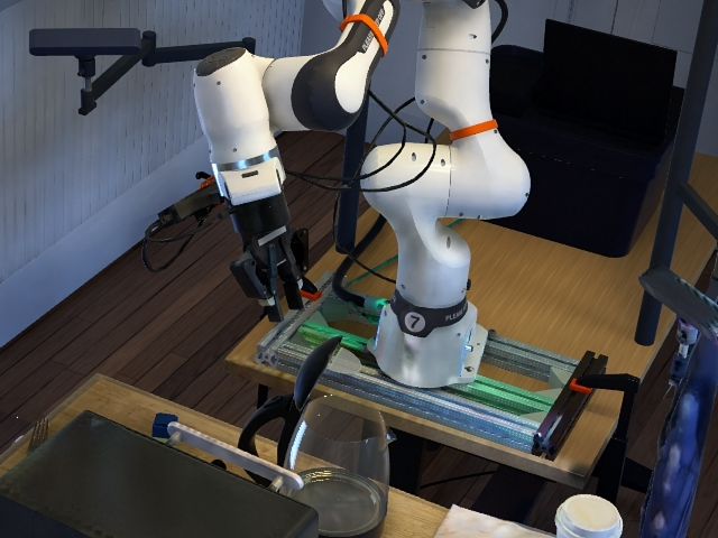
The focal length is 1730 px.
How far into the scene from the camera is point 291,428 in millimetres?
2353

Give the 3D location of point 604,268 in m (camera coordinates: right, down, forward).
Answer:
(0.452, -0.001, 3.187)

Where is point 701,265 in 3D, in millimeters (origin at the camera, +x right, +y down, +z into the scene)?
(640, -7, 3230)

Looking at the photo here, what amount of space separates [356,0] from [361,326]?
796 millimetres

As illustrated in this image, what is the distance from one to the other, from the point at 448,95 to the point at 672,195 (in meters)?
0.48

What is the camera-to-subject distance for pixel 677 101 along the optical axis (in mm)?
3262

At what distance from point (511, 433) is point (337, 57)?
29.79 inches

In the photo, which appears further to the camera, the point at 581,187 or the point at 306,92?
the point at 581,187

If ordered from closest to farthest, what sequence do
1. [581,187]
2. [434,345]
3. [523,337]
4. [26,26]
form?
[434,345], [523,337], [581,187], [26,26]

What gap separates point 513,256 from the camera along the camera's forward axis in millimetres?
3196

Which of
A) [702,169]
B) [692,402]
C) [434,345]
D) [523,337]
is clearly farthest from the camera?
[702,169]

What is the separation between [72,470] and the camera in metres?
2.15

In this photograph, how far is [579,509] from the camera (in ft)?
7.58

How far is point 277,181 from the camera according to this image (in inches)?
85.21

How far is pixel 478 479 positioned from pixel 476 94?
164.1 cm

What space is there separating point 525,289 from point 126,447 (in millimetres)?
1094

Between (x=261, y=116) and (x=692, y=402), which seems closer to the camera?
(x=261, y=116)

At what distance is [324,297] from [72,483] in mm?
894

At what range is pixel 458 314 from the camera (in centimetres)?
269.9

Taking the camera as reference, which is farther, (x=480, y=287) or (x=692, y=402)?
(x=480, y=287)

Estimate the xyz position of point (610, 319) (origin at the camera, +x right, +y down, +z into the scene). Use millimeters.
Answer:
(442, 90, 3036)

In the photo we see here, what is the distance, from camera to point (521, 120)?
3.14m

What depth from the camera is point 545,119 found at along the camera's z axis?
3182 millimetres
